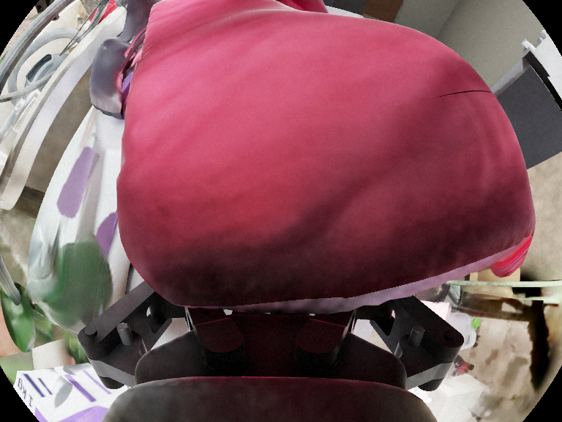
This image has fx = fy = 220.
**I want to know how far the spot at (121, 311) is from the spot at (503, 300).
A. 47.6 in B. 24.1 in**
A

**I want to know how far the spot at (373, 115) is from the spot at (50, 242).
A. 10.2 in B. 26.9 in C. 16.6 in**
A

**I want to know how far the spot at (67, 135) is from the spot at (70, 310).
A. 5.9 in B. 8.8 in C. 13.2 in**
C

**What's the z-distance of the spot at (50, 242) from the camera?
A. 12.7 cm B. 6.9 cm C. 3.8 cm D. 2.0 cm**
A

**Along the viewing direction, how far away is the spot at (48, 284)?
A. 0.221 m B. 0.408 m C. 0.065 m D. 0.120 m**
D

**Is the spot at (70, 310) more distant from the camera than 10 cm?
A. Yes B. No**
A

